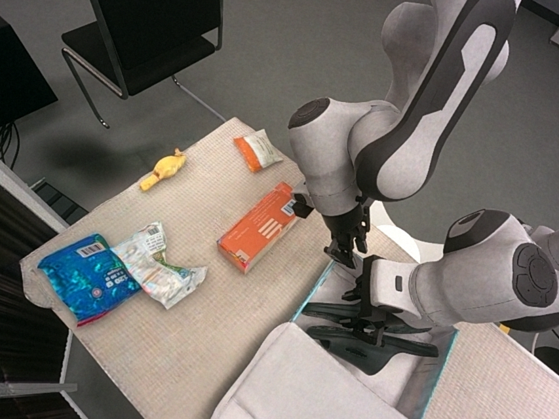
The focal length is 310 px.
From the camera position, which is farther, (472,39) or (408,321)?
(408,321)

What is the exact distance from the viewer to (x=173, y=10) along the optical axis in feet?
3.626

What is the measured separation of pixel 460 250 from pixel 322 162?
22.0cm

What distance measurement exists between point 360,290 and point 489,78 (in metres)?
0.493

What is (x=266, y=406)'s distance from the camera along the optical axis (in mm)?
568

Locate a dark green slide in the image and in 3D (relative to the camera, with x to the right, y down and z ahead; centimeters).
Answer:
[374,355], at (17.1, 26.3, 55.2)

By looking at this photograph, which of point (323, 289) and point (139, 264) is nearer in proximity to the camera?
point (139, 264)

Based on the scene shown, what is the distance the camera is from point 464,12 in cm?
30.2

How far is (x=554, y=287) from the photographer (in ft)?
1.036

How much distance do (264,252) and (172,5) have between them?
93.6cm

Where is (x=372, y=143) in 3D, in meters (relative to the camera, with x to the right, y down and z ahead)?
(0.117, -0.083, 0.385)

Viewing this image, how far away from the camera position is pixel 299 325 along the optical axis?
0.660m

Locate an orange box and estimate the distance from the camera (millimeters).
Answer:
(256, 228), 697 millimeters

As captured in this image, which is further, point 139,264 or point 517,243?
point 139,264

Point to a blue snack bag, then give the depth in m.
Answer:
[93,275], 0.627 m

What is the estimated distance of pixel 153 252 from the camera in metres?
0.631

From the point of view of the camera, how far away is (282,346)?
56.8cm

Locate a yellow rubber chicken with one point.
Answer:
[171, 165]

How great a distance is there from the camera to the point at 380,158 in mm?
371

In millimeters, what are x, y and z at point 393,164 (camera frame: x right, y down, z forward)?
(137, -54, 367)
